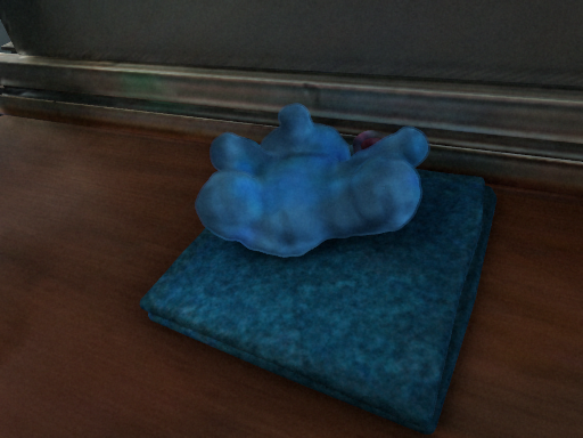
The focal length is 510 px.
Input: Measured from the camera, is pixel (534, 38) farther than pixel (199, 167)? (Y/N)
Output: N
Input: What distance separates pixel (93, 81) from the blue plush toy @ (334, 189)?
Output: 0.176 meters
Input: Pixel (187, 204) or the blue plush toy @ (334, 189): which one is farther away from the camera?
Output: pixel (187, 204)
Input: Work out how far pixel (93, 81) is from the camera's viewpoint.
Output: 0.276 meters
